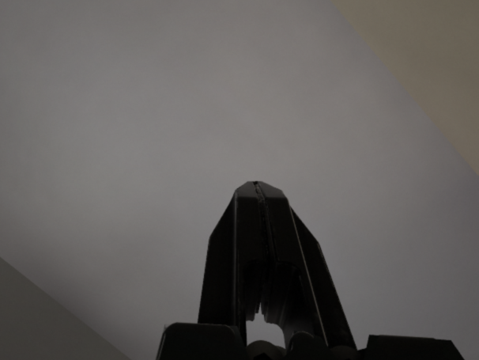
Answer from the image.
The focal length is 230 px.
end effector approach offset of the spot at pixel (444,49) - 27.8 cm
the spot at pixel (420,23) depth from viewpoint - 31.2 cm
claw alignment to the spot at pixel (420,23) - right: 23.4 cm, up: 7.2 cm
